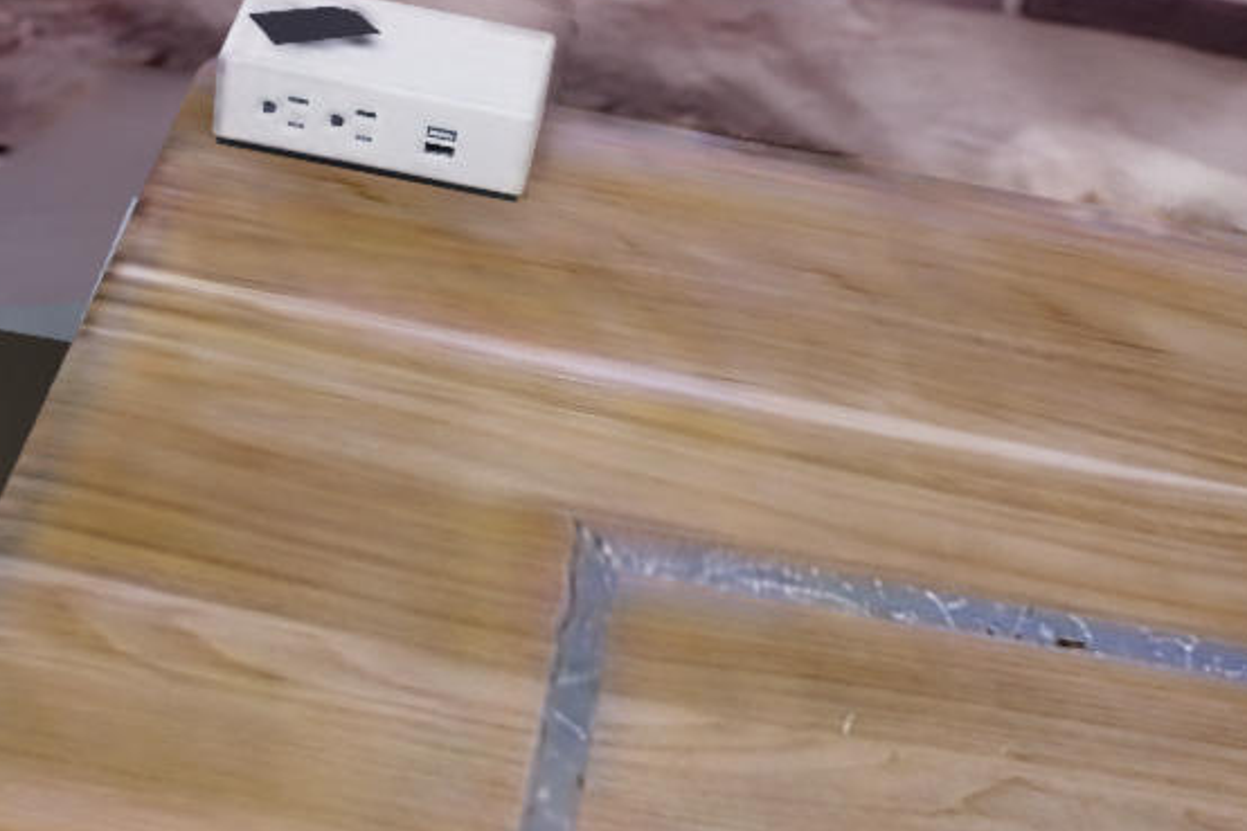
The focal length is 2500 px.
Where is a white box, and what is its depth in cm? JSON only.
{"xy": [295, 55], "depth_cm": 108.6}
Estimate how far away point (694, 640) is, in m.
0.922
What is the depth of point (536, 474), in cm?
97.7
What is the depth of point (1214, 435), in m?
1.065
